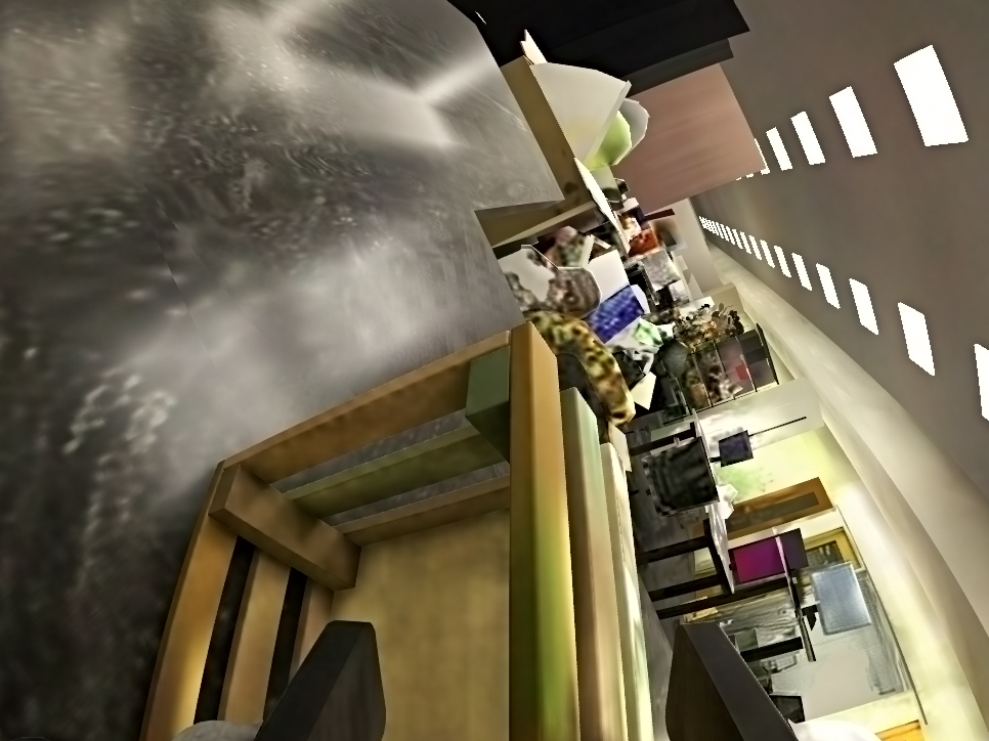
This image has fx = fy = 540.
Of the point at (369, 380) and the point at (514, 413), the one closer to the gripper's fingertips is the point at (514, 413).
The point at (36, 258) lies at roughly 10.6 cm from the camera.
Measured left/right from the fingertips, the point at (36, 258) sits 13.7 cm left.
